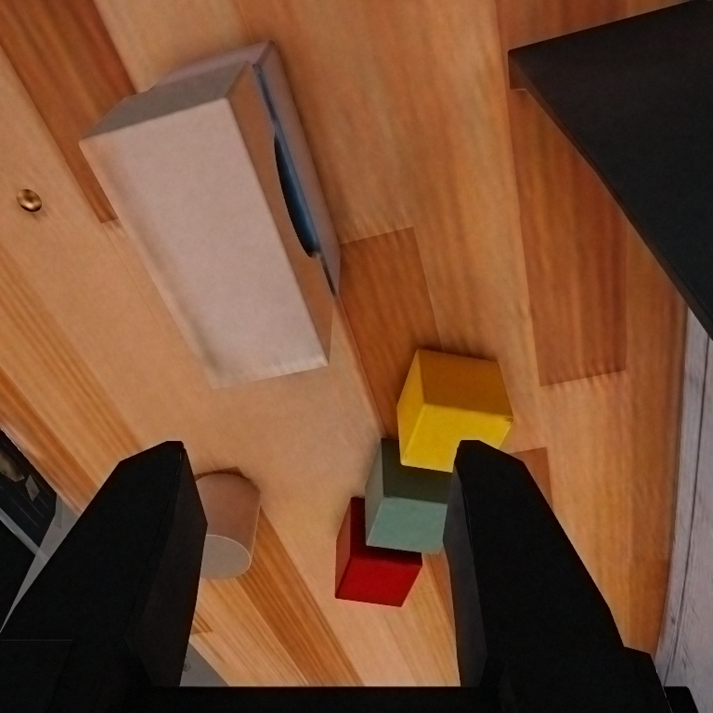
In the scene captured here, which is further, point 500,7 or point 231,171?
point 500,7

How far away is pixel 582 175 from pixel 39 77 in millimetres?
147

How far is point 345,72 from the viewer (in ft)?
0.516

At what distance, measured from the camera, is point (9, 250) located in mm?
189

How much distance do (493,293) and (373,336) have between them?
0.042 m

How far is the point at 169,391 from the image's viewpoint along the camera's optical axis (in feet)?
0.734

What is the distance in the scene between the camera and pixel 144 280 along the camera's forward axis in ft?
0.640

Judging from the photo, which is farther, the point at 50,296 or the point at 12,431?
the point at 12,431

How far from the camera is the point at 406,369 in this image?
21.7 cm

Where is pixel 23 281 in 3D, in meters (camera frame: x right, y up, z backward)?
(-0.105, 0.024, -0.196)

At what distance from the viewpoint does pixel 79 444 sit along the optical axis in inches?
9.47

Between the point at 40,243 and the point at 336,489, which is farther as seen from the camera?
the point at 336,489

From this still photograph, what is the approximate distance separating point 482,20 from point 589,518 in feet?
0.671

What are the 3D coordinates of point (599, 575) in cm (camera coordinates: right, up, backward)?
(11.5, -10.4, -29.5)

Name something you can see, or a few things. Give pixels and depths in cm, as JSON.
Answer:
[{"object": "natural wood arch block", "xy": [212, 231], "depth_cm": 12.1}, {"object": "yellow cube", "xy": [444, 410], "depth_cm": 18.9}]

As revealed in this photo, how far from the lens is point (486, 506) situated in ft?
0.315

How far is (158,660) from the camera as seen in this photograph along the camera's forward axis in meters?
0.087

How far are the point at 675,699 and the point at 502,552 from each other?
2.7 centimetres
